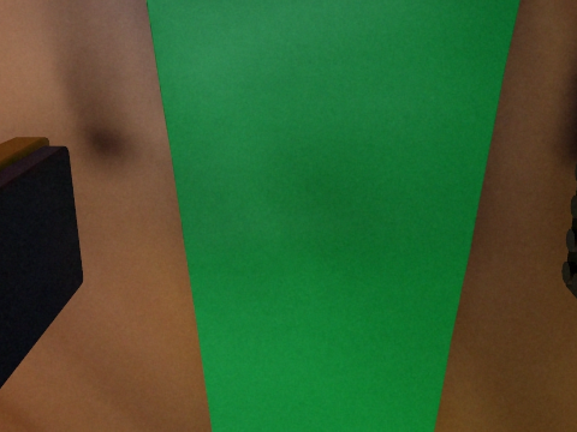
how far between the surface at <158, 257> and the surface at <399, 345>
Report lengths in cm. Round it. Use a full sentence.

Going straight from the surface at <158, 257> to the surface at <399, 345> covers 5 centimeters.

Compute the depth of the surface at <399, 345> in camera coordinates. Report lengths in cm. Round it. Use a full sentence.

The distance between the lens and the surface at <399, 345> is 13 centimeters.

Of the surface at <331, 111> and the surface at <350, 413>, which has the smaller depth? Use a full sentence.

Of the surface at <331, 111> and the surface at <350, 413>, the lower depth value goes to the surface at <331, 111>.

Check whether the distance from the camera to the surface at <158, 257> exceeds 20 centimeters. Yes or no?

No

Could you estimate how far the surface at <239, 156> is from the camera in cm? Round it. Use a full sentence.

The range from the camera to the surface at <239, 156> is 11 centimeters.

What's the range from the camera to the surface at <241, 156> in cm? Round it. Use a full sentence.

Seen from the camera, the surface at <241, 156> lies at a depth of 11 centimeters.

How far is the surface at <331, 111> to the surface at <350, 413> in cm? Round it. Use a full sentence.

In the real scene, the surface at <331, 111> and the surface at <350, 413> are separated by 8 centimeters, point to point.

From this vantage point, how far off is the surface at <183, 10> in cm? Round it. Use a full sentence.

From the lens, the surface at <183, 10> is about 9 centimeters away.

